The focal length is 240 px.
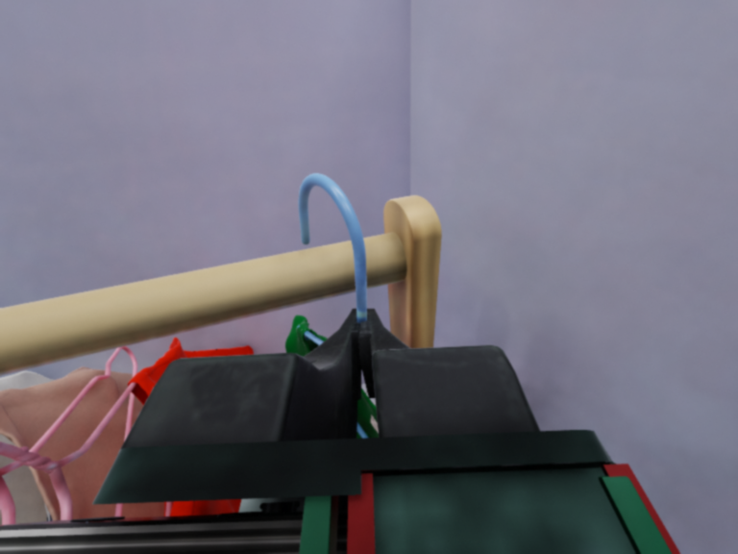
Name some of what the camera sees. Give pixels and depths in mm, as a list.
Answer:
- wooden clothes rack (159, 317): 112 mm
- pink hanger (43, 441): 170 mm
- blue hanger (342, 198): 92 mm

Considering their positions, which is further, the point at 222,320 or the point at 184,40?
the point at 184,40

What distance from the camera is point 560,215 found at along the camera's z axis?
0.27 meters

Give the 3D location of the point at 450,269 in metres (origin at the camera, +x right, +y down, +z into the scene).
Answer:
(0.156, -0.014, 0.462)

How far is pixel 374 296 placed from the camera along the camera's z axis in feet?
1.95

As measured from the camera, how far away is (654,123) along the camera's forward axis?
18.7 centimetres

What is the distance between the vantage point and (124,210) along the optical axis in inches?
13.17

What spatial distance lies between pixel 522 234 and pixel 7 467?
18.77 inches

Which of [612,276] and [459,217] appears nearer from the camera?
[612,276]

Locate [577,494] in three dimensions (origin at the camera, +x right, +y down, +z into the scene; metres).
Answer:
(0.022, 0.023, 0.026)

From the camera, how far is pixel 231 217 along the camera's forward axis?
1.285ft

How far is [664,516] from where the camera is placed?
0.848ft

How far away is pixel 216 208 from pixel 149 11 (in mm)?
218

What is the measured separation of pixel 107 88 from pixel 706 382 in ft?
2.20

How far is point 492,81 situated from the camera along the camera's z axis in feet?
0.95

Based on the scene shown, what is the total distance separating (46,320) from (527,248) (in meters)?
0.40

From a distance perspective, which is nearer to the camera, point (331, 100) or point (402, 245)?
point (402, 245)

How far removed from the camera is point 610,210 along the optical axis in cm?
22.6
